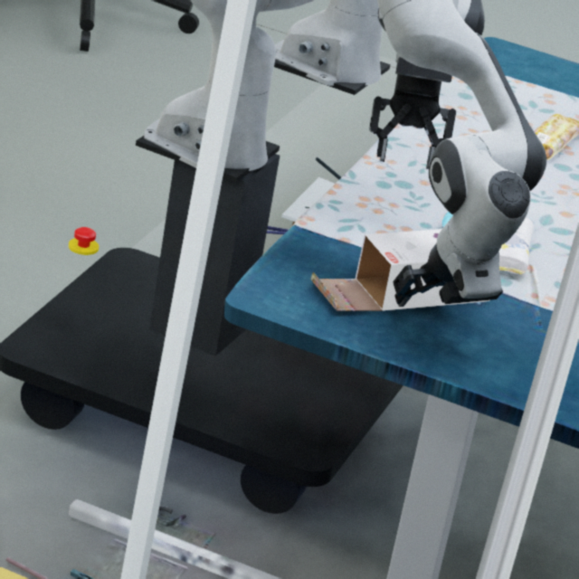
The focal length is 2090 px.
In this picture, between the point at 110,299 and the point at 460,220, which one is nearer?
the point at 460,220

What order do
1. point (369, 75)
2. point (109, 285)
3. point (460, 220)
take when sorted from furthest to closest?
point (109, 285) > point (369, 75) > point (460, 220)

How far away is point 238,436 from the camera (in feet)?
12.971

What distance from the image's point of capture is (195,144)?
364.7 centimetres

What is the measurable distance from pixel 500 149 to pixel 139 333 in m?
1.306

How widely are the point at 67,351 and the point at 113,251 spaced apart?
0.437m

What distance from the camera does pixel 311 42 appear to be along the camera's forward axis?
4063 millimetres

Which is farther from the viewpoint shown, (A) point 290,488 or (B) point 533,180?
(A) point 290,488

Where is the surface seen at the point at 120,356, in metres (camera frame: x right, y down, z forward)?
(-0.334, 0.134, 4.133)

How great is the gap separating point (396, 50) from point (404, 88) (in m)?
0.261

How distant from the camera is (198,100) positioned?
143.52 inches

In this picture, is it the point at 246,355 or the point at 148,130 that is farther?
the point at 246,355

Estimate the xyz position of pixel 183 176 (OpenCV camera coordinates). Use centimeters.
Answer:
(-18.8, -19.9, 369.1)

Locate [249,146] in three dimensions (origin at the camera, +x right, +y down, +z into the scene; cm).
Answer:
(-7.0, -25.1, 364.9)

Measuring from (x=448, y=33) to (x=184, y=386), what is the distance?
1.187 m

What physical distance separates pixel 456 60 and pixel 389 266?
1.331 ft

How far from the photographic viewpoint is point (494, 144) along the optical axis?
10.212ft

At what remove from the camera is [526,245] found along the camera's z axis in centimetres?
353.3

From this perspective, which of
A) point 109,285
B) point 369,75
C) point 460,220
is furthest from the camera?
point 109,285

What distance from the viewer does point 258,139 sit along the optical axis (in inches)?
144.08

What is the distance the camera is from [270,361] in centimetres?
420.8

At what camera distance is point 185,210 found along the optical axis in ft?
12.193

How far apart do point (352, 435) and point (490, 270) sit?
947 millimetres
